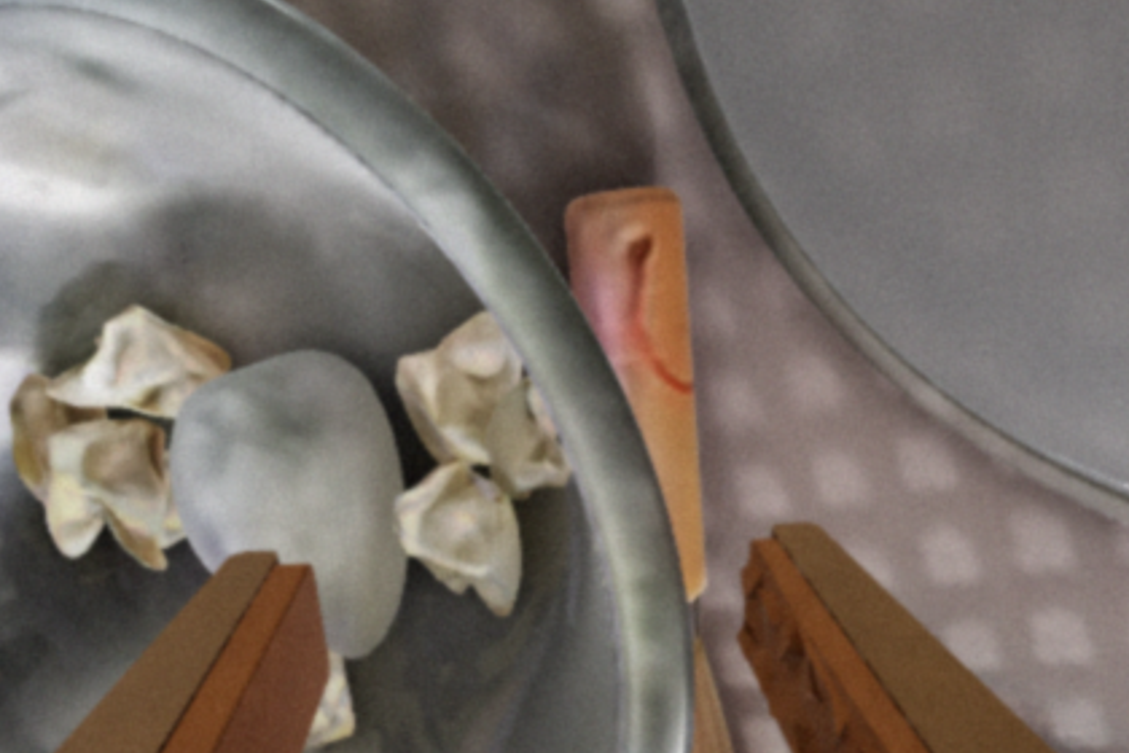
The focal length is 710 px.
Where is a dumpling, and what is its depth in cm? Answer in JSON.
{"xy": [485, 547], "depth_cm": 19.0}
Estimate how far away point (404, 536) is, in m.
0.193
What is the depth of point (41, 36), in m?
0.127
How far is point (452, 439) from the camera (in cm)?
18.2
